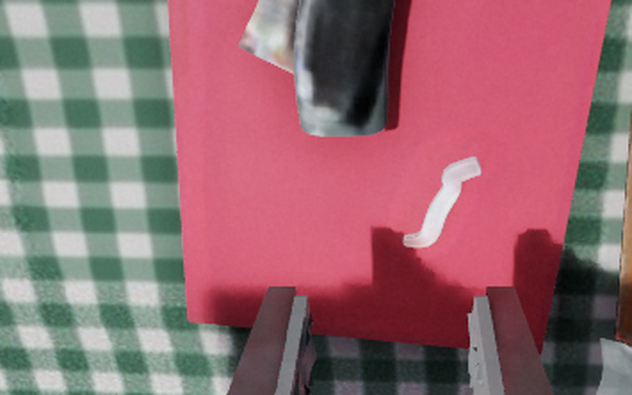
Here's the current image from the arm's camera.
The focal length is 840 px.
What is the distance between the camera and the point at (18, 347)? 23.6 centimeters.
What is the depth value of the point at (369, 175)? 18.9 centimeters.
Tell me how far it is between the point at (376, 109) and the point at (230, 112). 3.7 centimeters.
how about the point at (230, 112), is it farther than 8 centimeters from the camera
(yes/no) Yes.
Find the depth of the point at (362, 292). 20.4 centimeters.
